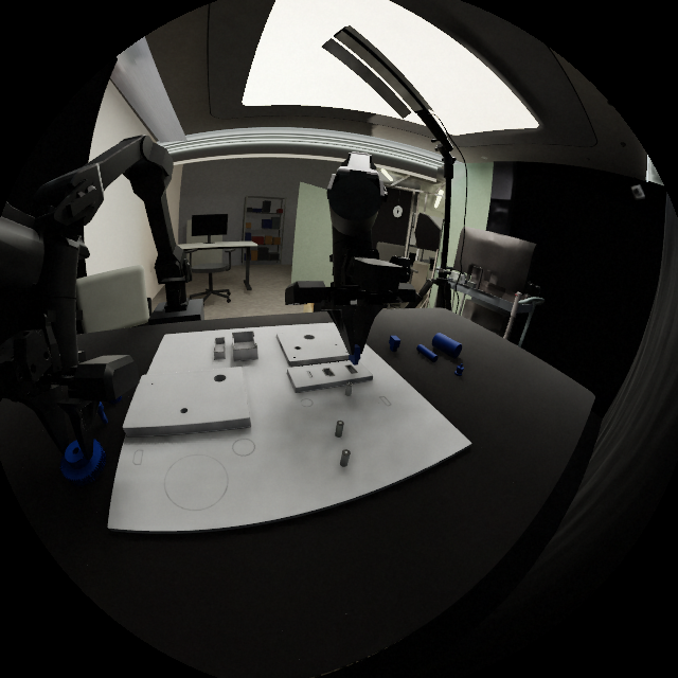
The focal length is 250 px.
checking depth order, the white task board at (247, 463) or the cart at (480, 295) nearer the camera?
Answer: white task board
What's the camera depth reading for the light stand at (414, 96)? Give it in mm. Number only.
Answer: 464
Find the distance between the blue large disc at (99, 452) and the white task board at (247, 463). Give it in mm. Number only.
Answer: 169
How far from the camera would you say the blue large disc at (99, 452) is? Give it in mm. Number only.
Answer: 149
